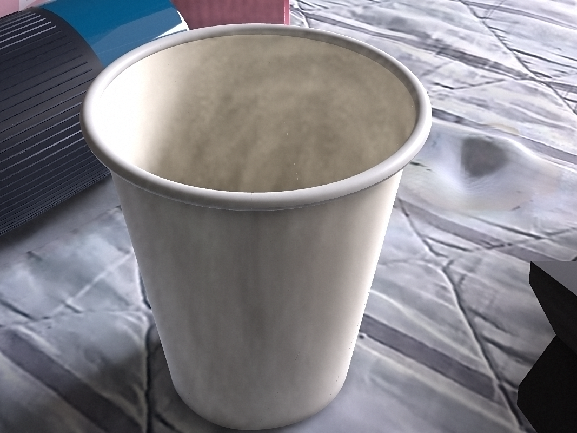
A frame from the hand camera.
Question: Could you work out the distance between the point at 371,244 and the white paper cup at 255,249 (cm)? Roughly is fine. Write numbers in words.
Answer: Three centimetres.

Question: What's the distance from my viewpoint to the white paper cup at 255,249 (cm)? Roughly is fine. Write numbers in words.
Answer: Twelve centimetres.

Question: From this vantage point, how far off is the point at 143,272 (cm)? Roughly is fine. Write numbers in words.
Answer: Fifteen centimetres.

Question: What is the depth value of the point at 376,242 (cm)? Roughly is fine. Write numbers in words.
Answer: Fourteen centimetres.

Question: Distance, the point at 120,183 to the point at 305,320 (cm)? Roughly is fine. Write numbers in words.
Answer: Five centimetres.

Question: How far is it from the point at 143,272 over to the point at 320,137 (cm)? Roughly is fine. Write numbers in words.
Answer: Six centimetres.

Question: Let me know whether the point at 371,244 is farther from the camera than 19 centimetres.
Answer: No.

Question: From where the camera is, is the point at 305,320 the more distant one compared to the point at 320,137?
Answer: No.

